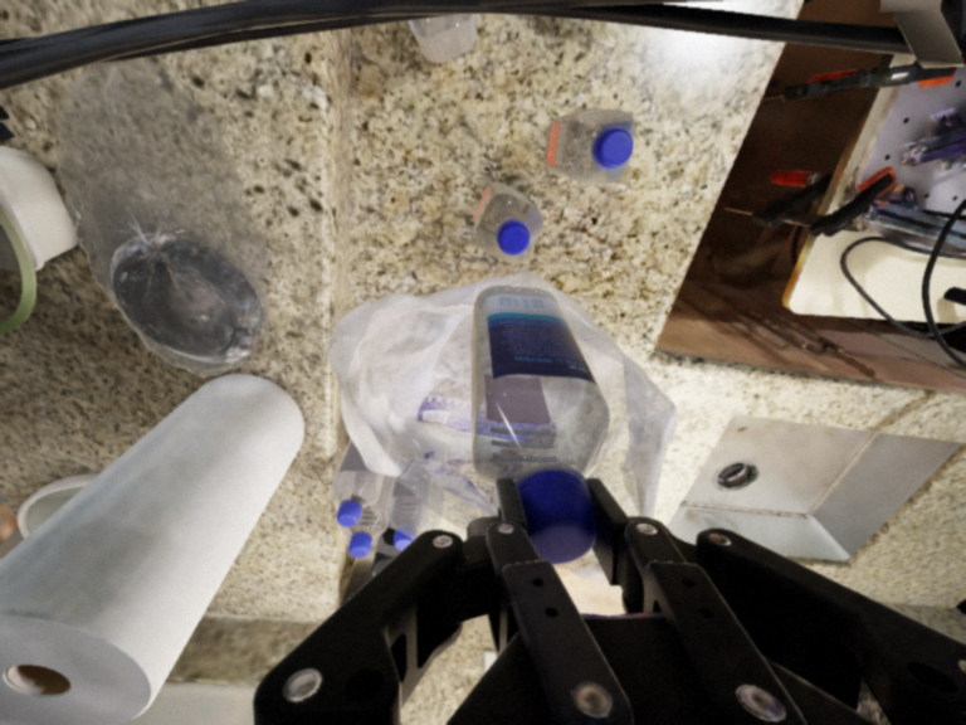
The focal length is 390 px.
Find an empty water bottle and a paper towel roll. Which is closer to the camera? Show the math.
Empty water bottle: pixel (545, 405), depth ≈ 16.4 cm
Paper towel roll: pixel (116, 599), depth ≈ 26.3 cm
Compare the depths: 16.4 < 26.3
Answer: empty water bottle
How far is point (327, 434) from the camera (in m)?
0.543
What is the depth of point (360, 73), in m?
0.440
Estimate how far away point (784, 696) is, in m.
0.061
